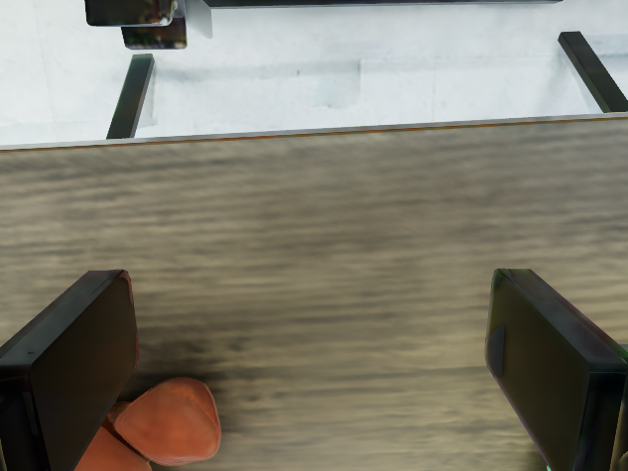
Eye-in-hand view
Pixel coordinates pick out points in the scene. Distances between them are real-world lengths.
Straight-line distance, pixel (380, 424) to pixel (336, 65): 73cm.
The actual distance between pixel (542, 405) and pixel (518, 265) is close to 6cm.
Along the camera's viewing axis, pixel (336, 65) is 79cm out.
